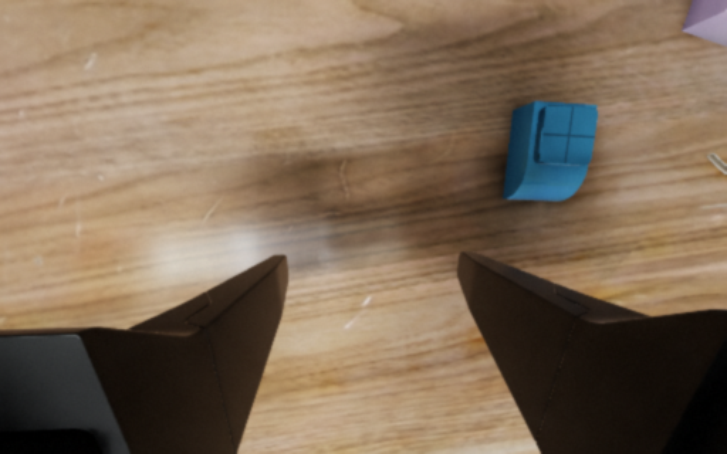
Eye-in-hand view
d(point 683,270, the blue toy building block @ 553,152): 12.8cm
estimated depth of the blue toy building block @ 553,152: 14.2cm
estimated 3D distance, point 178,240 to point 652,234: 27.1cm
point 90,101/point 652,234 farther from lens: Point 652,234
Distance (point 90,101, point 436,115): 17.3cm
measured depth of point 720,197: 17.7cm
point 720,197 / point 416,369 distance: 20.6cm
point 436,115 depth value: 15.9cm
